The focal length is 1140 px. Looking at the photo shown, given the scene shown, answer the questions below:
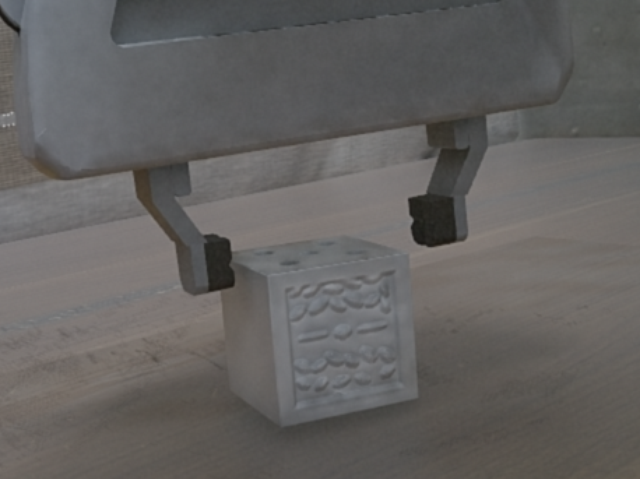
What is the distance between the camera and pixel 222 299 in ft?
1.39

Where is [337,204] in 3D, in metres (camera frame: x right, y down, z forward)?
(0.014, -0.029, 0.938)

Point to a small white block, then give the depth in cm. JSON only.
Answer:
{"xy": [327, 303], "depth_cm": 38.6}

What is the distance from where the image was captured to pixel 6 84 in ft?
2.85

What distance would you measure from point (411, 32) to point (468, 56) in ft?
0.08

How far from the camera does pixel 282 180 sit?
109.9cm

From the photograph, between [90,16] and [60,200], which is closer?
[90,16]

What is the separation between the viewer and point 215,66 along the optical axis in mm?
366

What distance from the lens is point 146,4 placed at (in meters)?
0.36

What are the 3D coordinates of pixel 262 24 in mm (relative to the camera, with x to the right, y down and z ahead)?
(-19, -71, 374)

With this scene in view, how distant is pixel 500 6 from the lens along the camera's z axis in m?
0.41

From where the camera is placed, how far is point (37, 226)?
0.90 meters

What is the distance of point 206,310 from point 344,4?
24.0 cm

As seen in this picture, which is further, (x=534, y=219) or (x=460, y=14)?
(x=534, y=219)

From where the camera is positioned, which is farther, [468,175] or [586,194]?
[586,194]

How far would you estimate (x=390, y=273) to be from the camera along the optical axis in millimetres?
394

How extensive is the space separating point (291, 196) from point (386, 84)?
0.63 metres

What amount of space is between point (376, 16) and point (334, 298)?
9.8 centimetres
